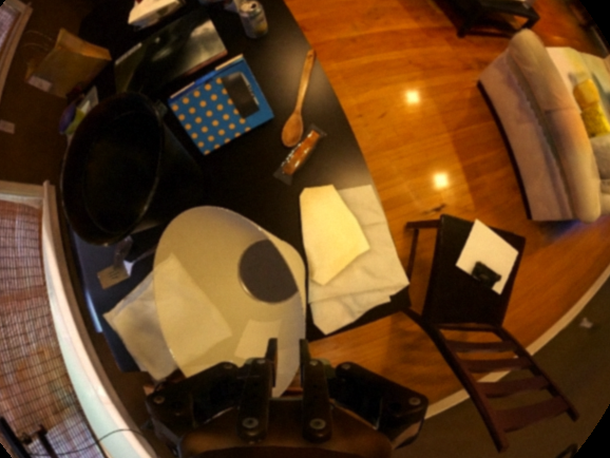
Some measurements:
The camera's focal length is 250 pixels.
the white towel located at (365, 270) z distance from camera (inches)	21.8
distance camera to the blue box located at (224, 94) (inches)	18.8
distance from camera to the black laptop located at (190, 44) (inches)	22.1
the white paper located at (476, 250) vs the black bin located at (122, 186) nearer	black bin
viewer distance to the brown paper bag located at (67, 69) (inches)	17.8
